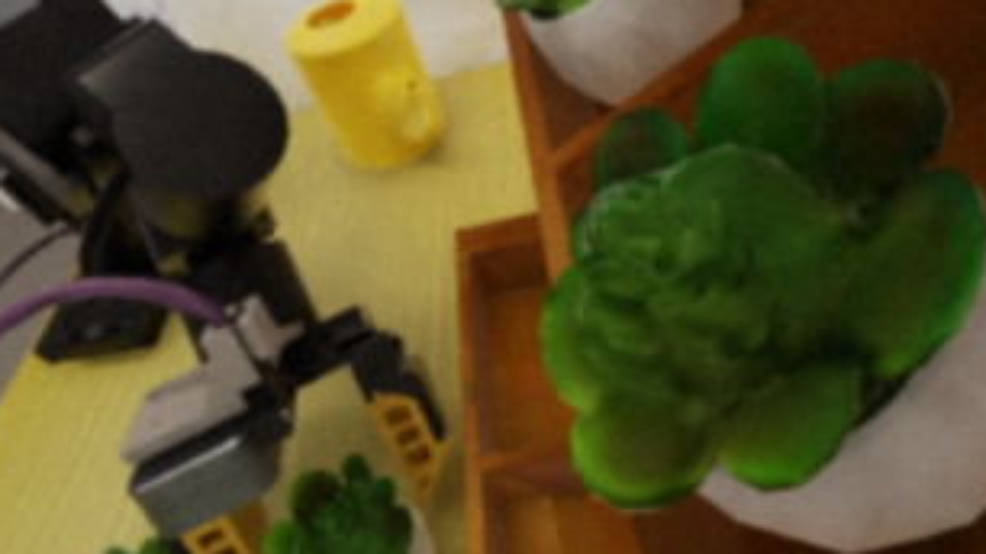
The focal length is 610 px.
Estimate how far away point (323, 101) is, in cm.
47.0
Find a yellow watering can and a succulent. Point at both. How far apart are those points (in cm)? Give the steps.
Yellow watering can: pixel (368, 69), depth ≈ 44.4 cm
Succulent: pixel (600, 14), depth ≈ 16.1 cm
Difference in the image plane ≈ 12.2 cm
Depth difference = 44.4 − 16.1 = 28.3 cm
Distance = √(difference in the image plane² + depth difference²) = √(12.2² + 28.3²) = 30.8 cm
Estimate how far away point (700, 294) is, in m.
0.070
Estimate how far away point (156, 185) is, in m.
0.202
